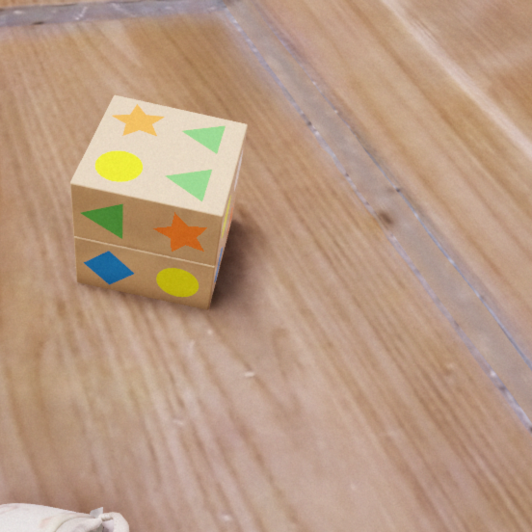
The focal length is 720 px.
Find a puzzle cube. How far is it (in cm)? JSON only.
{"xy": [156, 173], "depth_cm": 23.9}
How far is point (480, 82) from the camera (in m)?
0.405
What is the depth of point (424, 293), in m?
0.292
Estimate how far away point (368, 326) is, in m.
0.276
